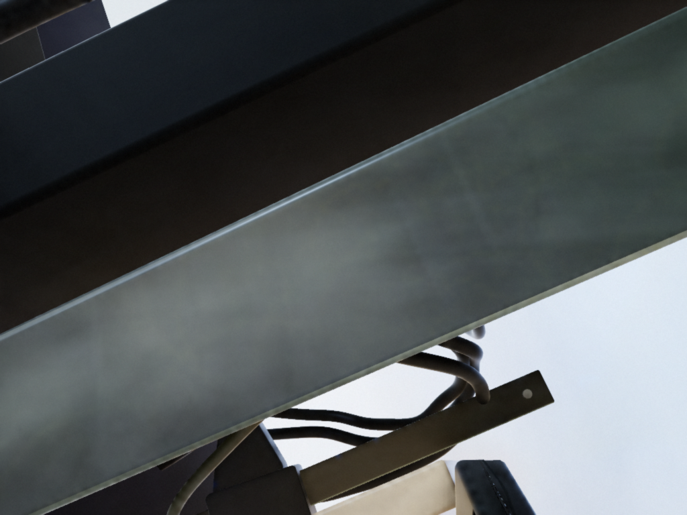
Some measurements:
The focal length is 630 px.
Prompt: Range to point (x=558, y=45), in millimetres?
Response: It's about 208mm away.

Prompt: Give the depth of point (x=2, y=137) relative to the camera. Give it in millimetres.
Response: Its depth is about 183mm.

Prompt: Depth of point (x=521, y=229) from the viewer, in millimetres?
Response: I'd say 52mm.

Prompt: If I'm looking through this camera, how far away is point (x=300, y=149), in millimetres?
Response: About 203mm.

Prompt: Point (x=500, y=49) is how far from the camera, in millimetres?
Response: Depth: 197mm.

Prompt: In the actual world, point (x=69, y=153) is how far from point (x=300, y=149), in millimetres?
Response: Approximately 68mm.

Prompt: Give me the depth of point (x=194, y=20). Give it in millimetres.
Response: The camera is 183mm from point (x=194, y=20).

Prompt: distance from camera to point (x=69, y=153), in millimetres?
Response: 177mm or so.

